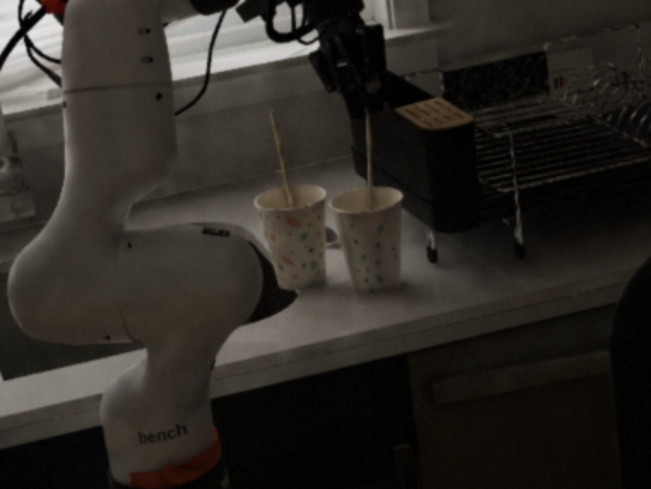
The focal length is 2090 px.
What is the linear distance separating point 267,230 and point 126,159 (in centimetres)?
54.7

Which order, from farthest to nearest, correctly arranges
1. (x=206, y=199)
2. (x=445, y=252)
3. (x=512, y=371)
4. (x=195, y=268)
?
(x=206, y=199) → (x=445, y=252) → (x=512, y=371) → (x=195, y=268)

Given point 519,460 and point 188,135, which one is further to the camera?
point 188,135

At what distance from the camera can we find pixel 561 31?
308.5cm

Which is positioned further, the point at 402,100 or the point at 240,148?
the point at 240,148

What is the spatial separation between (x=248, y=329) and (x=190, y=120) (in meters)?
0.560

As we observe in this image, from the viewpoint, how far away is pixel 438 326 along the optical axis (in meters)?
2.434

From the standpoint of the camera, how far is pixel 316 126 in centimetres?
299.2

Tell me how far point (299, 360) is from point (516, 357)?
0.273 m

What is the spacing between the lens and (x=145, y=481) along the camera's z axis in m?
2.071

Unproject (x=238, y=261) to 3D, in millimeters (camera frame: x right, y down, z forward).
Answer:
(-83, 16, 2007)

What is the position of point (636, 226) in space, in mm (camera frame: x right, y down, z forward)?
(386, -23, 2616)

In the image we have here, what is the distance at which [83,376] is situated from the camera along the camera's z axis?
2.383 m

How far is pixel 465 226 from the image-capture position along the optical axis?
251.6cm

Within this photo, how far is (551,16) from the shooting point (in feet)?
10.081

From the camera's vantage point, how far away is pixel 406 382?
247.1 centimetres

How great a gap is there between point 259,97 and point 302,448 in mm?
674
